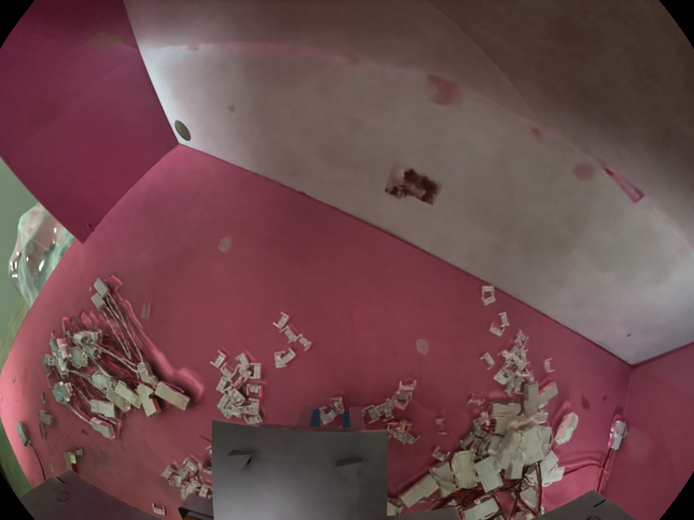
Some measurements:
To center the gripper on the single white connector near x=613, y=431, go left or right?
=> Right
